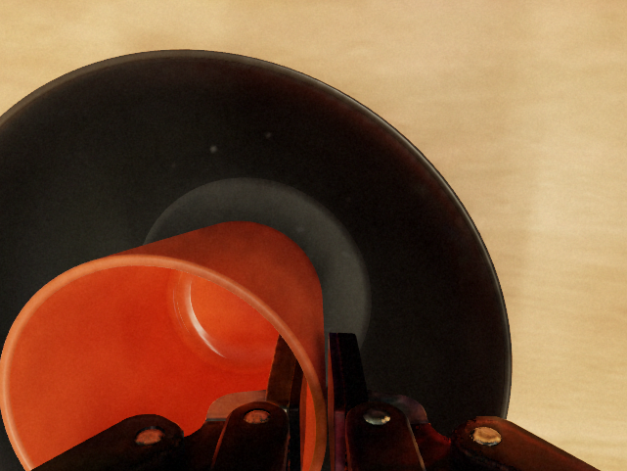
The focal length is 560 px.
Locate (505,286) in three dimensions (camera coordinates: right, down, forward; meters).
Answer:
(0.071, 0.019, 0.207)

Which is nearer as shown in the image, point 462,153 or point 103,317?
point 103,317

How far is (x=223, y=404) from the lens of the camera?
0.114 metres

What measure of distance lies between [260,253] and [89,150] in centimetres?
7.6

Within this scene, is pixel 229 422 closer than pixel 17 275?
Yes

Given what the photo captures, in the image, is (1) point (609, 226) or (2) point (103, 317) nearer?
(2) point (103, 317)

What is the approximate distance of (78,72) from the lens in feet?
0.465

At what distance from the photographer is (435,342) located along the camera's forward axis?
0.189 m

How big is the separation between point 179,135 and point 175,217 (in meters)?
0.035

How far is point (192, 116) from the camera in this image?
0.183m

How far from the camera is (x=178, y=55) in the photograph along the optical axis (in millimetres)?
137

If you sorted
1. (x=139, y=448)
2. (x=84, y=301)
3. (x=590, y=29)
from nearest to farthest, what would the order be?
(x=139, y=448)
(x=84, y=301)
(x=590, y=29)

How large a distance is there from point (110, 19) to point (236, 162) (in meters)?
0.070

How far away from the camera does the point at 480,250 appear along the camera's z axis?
0.452 feet

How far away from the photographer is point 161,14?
0.663 feet

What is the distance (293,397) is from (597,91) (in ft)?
0.486

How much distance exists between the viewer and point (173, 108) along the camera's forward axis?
0.585ft

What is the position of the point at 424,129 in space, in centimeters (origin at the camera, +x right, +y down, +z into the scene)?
(3.9, -3.7, 19.8)

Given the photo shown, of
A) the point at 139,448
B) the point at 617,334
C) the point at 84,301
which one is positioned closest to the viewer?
the point at 139,448

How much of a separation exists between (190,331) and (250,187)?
0.058 m

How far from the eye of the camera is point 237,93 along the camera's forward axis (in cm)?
17.0

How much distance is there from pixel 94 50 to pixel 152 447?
0.165 m

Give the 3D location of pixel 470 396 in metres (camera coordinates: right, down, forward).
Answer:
(0.048, 0.049, 0.168)
